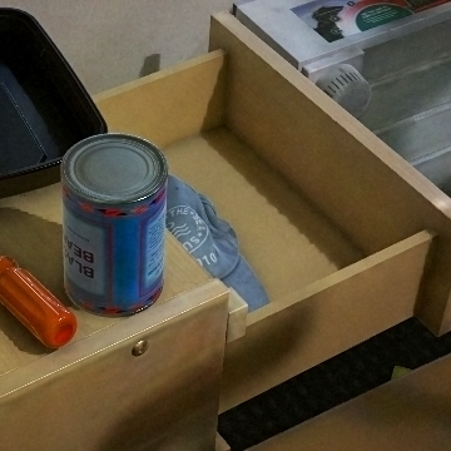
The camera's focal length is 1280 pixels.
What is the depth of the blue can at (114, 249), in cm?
93.4
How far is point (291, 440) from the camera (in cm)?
90.5
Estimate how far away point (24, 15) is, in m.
1.144
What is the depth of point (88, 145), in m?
0.905
